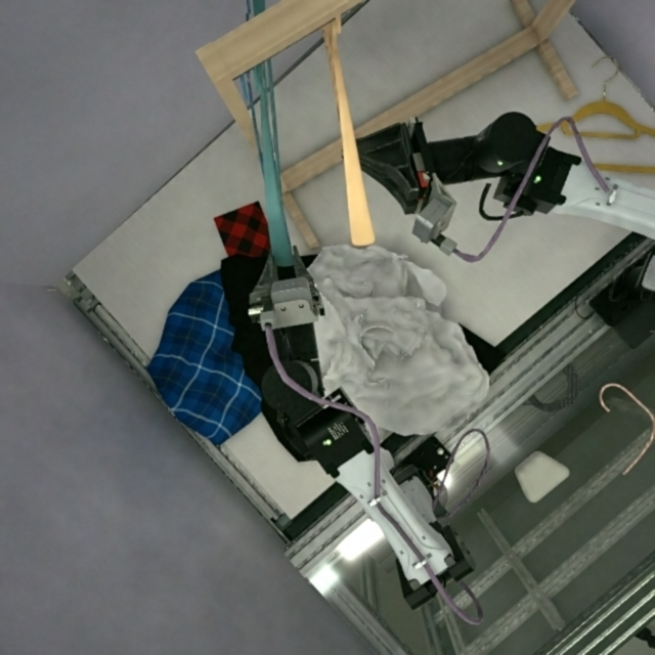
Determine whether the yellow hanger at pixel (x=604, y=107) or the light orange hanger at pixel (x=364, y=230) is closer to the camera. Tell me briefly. The light orange hanger, by the look of it.
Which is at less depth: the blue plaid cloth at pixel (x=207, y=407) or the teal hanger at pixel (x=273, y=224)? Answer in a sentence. It's the teal hanger.
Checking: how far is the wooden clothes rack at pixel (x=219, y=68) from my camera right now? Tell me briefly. About 22 in from the camera.
